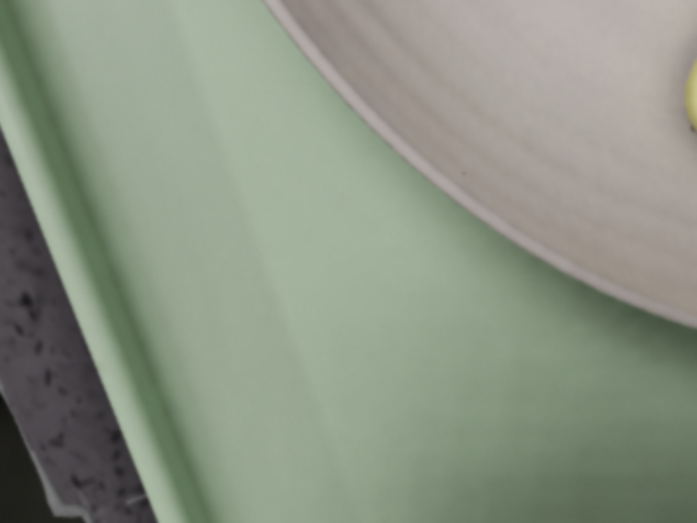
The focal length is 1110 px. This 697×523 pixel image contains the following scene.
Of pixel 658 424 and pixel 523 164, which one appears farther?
pixel 658 424

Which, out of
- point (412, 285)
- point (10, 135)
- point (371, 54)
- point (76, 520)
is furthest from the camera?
point (76, 520)

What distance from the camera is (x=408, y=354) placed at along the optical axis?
19.3 cm

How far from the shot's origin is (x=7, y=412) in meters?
1.026

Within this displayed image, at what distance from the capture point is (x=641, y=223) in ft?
0.501

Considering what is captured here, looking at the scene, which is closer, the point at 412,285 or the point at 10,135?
the point at 10,135

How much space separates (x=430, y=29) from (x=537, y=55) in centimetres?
1.7

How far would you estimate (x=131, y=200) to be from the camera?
0.184 metres

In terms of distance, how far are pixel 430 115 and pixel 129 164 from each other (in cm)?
6.3

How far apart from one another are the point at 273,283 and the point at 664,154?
0.068 m

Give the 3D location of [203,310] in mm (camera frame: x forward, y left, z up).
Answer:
(188, 25, -8)

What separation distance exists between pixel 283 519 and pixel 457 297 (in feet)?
0.163

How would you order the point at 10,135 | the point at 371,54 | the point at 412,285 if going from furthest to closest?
1. the point at 412,285
2. the point at 10,135
3. the point at 371,54

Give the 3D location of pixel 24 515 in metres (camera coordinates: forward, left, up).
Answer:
(1.040, 0.307, -0.241)

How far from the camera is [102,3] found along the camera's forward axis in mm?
180

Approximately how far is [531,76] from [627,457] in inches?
3.14

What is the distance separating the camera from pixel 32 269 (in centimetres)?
18.7

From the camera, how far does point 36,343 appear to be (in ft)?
0.618

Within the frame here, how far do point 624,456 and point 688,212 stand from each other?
5.9 cm

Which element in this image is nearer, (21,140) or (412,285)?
(21,140)

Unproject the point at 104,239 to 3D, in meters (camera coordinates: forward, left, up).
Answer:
(0.183, 0.040, 0.004)

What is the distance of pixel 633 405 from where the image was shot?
0.199m

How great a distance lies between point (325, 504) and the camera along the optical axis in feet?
0.638
